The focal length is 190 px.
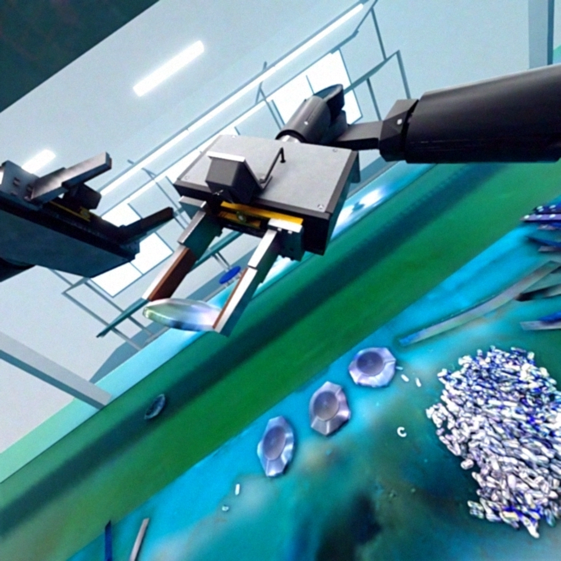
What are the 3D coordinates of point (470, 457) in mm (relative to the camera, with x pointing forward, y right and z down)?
(146, 144, 135)

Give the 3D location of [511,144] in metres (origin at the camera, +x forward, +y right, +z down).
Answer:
(0.154, 0.186, -0.109)

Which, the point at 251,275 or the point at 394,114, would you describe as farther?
the point at 394,114

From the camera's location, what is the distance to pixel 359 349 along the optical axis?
26.8 cm

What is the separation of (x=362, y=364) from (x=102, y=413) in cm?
78.8

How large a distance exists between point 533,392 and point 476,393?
34 millimetres

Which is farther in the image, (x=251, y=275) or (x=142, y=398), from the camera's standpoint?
(x=142, y=398)

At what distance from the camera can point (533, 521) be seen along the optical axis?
0.115 metres

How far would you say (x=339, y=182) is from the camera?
0.146m

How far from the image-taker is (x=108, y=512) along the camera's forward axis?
296 mm

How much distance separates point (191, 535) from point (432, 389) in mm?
303

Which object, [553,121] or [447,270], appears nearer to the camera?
[553,121]

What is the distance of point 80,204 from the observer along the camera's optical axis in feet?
0.792

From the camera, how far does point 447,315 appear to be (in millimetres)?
238

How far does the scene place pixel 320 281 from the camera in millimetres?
466

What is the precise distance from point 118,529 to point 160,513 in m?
0.080

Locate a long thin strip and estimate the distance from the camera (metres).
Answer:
(504,295), 0.217 metres

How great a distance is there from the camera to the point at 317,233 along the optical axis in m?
0.147
